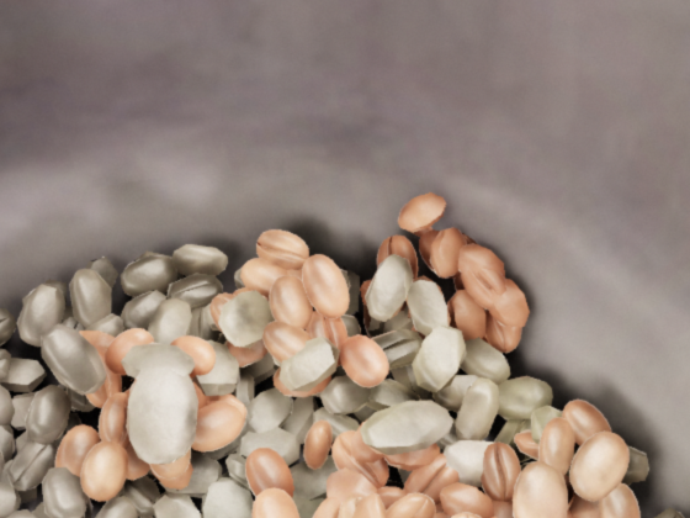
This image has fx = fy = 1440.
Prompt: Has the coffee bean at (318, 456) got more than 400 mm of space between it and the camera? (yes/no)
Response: No

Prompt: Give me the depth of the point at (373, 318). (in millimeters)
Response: 263 mm

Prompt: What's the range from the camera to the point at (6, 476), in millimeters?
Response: 257 mm

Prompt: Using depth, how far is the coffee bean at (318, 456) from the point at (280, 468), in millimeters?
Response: 7 mm

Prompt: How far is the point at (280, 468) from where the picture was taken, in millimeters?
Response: 248 mm

